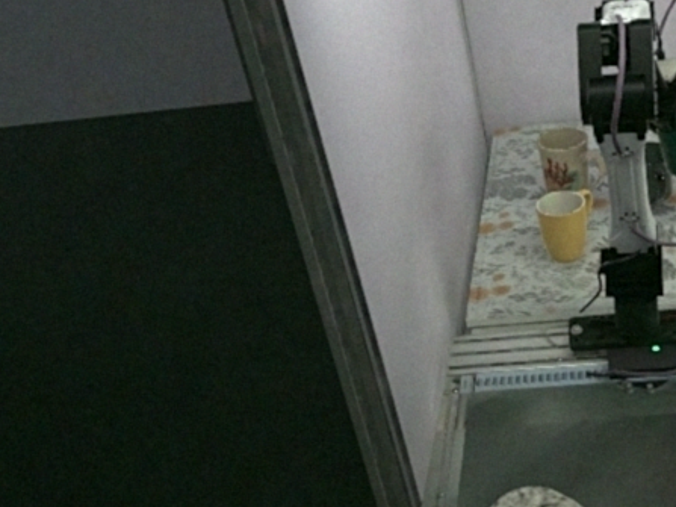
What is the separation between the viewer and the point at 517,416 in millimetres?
1209

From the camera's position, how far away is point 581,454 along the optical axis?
112.2cm

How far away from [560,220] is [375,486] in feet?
1.767

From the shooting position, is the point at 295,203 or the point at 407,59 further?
the point at 407,59

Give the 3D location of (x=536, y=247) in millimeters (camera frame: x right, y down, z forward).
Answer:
(344, -10, 1548)

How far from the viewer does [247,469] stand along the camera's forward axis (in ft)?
7.850

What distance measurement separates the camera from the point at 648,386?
1.178m

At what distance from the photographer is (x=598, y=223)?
1.566 meters

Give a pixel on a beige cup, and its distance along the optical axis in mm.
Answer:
(557, 146), 1620 mm

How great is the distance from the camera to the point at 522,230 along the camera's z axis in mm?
1604

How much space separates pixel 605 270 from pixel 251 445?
1.453 m

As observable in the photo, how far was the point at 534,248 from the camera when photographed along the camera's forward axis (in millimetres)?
1546

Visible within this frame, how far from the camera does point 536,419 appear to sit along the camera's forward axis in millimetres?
1195

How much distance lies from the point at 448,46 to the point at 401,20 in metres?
0.392

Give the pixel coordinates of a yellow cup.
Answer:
(560, 227)

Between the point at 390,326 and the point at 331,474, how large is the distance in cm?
132.7

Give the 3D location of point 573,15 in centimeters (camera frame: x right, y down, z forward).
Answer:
(48.3, -49.0, 180.6)
